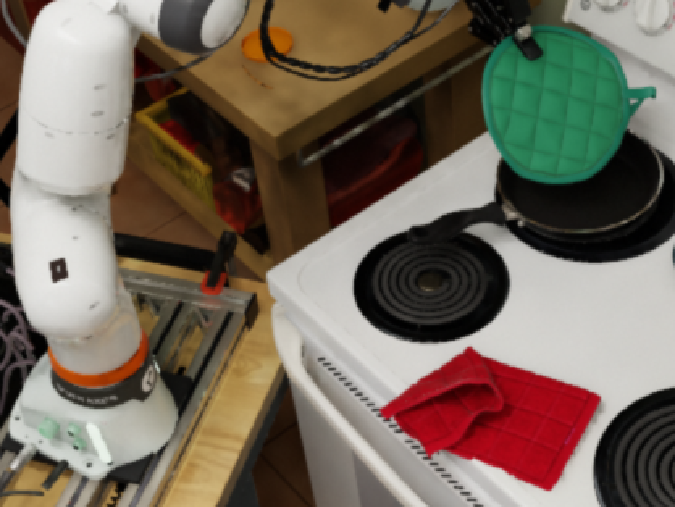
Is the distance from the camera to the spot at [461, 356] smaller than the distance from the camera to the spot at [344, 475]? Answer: yes
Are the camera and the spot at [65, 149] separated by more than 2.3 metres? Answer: no
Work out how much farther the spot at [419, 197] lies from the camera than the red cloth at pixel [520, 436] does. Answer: 0.29 metres
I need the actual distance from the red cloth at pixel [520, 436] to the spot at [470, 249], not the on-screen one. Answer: 0.31 metres
